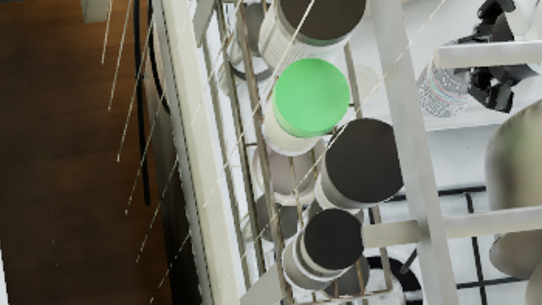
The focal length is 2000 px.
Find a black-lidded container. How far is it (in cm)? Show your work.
Position in the image: (343, 250)
Edges: (301, 229), (344, 272)
Span in pixels = √((344 - 301)² + (272 - 229)²) = 61 px
Real span ≈ 4.3 cm
Depth = focal length · real span / span in pixels = 2000 · 4.3 / 61 = 141.0 cm
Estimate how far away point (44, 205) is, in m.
3.210
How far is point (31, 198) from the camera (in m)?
3.210
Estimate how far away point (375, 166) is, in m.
1.441
